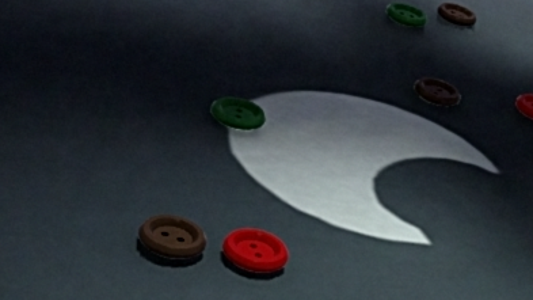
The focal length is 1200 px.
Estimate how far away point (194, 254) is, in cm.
19.9
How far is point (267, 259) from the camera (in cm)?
20.2
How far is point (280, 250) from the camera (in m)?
0.21
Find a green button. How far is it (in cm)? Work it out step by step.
Pixel: (227, 106)
Opposite edges: (211, 104), (265, 122)
Size in pixels = √((265 − 211)² + (122 − 104)²) = 57 px
Actual size ≈ 1.1 cm
Depth = focal length × actual size / size in pixels = 1200 × 1.1 / 57 = 23.2 cm
